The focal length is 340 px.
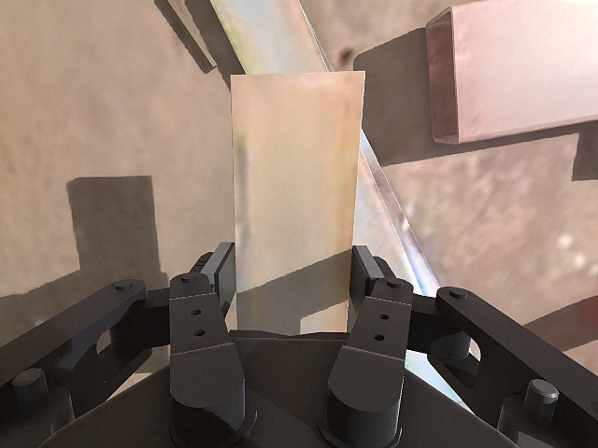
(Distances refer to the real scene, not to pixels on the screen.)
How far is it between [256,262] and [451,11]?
17.4 cm

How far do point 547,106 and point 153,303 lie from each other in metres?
0.236

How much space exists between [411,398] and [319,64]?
20.6 cm

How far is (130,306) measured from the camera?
99 millimetres

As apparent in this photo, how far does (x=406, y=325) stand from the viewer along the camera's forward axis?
0.080 metres

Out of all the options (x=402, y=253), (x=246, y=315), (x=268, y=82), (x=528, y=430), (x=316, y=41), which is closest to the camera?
(x=528, y=430)

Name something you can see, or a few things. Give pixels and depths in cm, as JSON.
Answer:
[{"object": "short flat offcut", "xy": [282, 295], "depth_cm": 15.5}, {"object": "thin metal strip", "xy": [179, 17], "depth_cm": 21.6}]

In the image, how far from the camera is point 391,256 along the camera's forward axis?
0.845 feet

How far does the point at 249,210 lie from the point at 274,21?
13.9 cm

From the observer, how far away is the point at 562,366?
0.245 feet

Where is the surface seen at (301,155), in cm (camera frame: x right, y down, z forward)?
(0.1, -2.8, 13.7)

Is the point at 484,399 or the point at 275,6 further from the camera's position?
the point at 275,6

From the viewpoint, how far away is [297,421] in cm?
6.0

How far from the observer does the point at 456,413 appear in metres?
0.063

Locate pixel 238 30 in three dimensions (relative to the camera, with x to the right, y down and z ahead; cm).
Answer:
(-3.8, -12.1, 21.3)

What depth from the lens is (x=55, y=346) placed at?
0.077 meters

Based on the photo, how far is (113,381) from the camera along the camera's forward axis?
0.095 meters

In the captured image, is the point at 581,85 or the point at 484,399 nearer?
the point at 484,399
